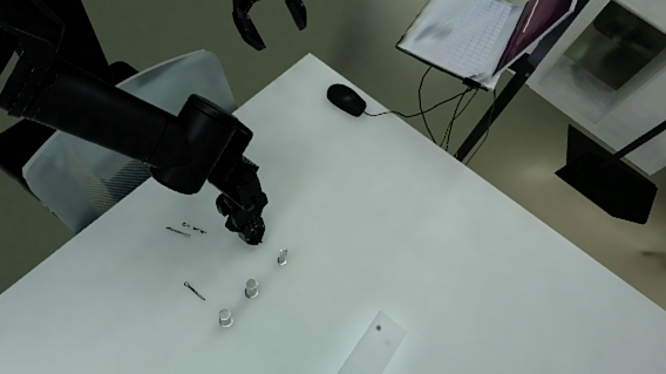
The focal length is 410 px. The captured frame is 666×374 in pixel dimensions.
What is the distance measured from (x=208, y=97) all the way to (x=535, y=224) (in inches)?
34.71

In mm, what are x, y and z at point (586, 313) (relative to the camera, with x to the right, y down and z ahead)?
(598, 298, 940)

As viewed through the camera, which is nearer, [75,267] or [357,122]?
[75,267]

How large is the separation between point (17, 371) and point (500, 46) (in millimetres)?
1236

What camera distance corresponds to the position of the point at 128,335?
0.760m

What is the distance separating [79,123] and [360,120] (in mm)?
727

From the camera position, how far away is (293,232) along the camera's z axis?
0.907m

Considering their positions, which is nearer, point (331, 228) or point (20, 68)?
point (20, 68)

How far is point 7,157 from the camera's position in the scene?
136.9cm

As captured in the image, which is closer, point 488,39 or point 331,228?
point 331,228

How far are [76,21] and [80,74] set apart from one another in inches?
27.61

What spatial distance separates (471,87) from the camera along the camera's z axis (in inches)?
38.01

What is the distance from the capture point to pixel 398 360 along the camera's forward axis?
0.821m

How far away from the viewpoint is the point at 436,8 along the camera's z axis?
110.6cm

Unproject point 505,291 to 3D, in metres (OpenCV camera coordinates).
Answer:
(0.401, 0.241, 0.931)

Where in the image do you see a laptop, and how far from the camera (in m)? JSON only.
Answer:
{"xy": [475, 52], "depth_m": 1.028}

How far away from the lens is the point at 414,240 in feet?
3.114

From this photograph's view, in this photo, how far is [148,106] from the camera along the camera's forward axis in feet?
1.683

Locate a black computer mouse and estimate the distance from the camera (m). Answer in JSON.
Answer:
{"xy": [353, 101], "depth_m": 1.066}

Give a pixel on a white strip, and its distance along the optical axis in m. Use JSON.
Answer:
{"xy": [373, 359], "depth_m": 0.810}
